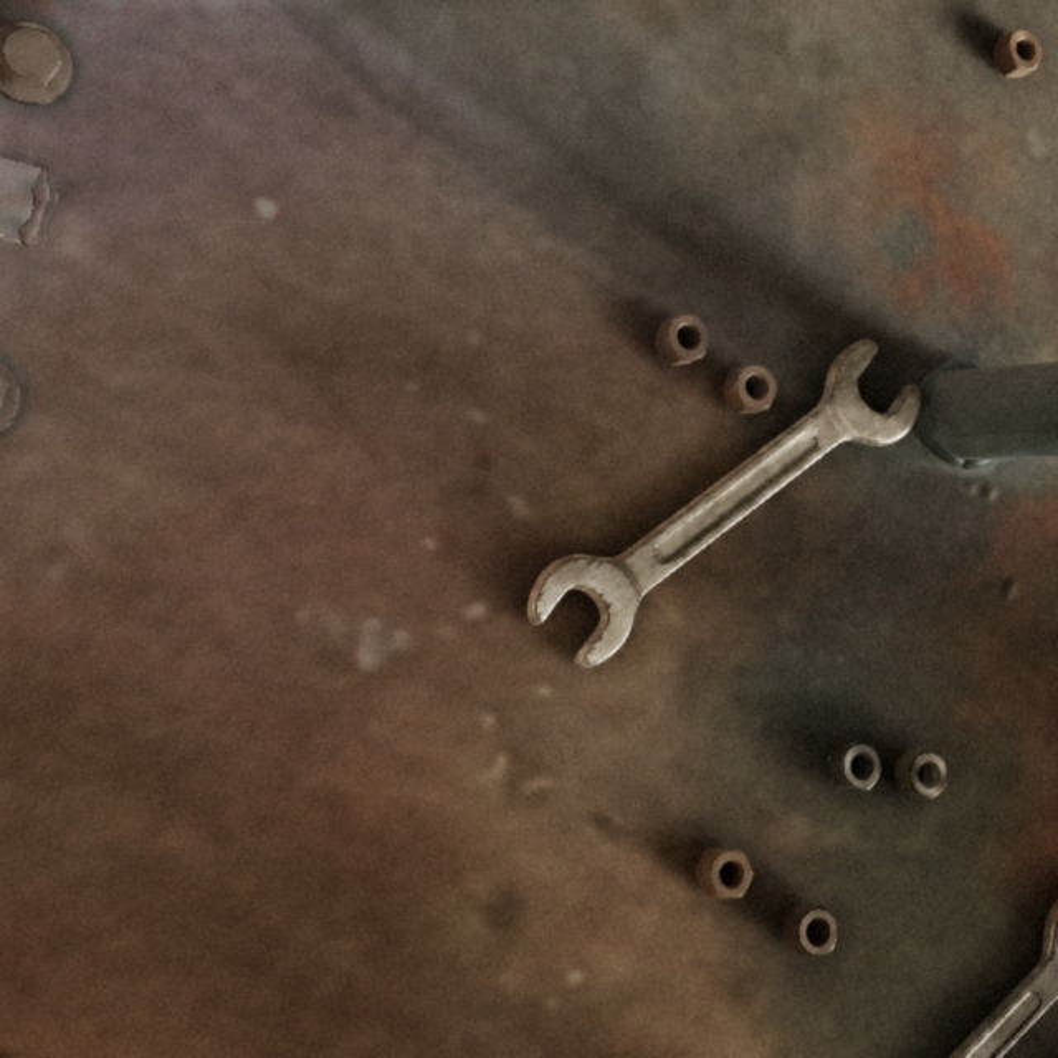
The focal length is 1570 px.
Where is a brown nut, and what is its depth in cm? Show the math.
Pixel: (744, 872)
Edges: (696, 872), (753, 872)
Apparent size = 753 - 696 = 57 px
Physical size: about 1.8 cm
Distance = focal length * physical size / apparent size = 1570 * 1.8 / 57 = 49.6 cm
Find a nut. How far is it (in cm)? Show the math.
Pixel: (910, 762)
Edges: (894, 774), (947, 774)
Apparent size = 947 - 894 = 53 px
Physical size: about 1.7 cm
Distance = focal length * physical size / apparent size = 1570 * 1.7 / 53 = 50.4 cm
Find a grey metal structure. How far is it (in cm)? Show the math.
Pixel: (991, 417)
Edges: (985, 366), (985, 464)
Apparent size = 464 - 366 = 98 px
Physical size: about 3.5 cm
Distance = focal length * physical size / apparent size = 1570 * 3.5 / 98 = 56.1 cm
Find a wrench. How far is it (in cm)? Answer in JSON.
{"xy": [842, 410], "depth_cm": 51.7}
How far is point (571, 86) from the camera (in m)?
0.499
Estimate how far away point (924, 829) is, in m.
0.518
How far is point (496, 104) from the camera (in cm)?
48.8
